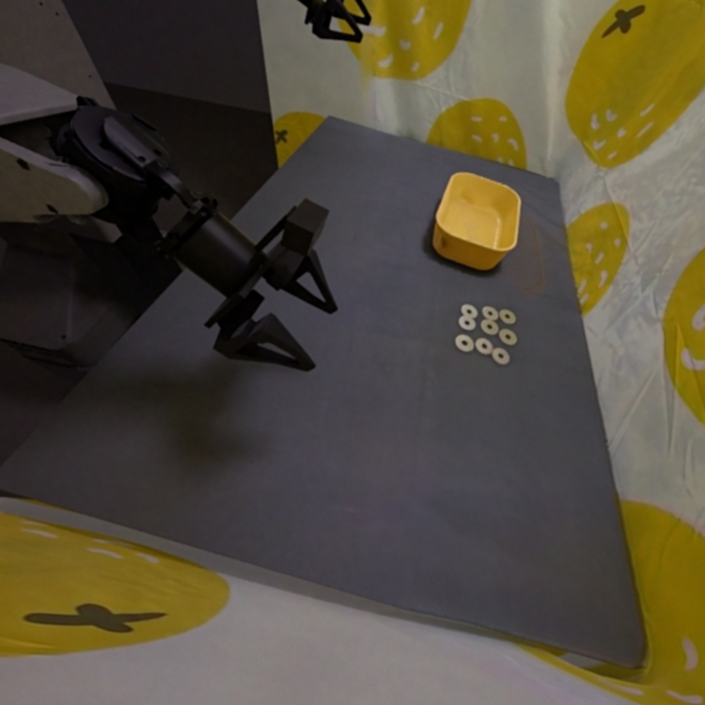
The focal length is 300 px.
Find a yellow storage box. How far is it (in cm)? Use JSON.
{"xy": [489, 236], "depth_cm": 67.7}
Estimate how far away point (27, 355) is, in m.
0.821
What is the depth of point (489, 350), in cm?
49.8
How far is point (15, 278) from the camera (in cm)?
74.9
